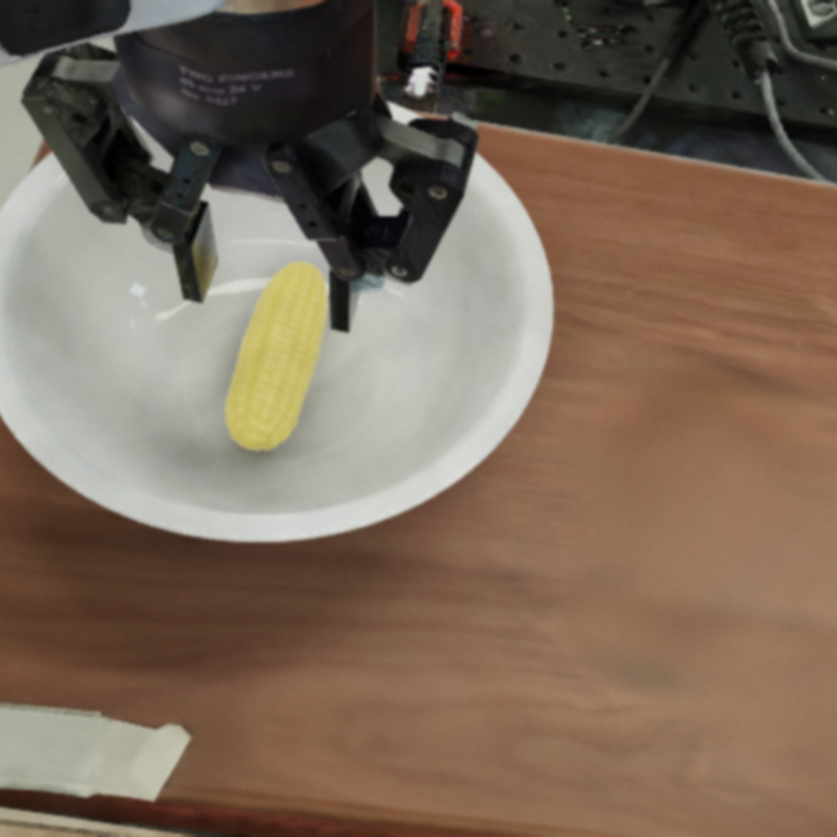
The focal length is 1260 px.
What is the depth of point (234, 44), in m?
0.327
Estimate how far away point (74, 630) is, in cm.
46.5
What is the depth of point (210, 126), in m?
0.352
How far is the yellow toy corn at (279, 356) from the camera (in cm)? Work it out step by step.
Real size: about 3.0 cm
Endpoints: (242, 345), (315, 367)
Size in the image = sqrt((315 - 242)^2 + (367 - 345)^2) = 76 px
Depth = focal length * real size / size in the image = 1260 * 3.0 / 76 = 49.7 cm
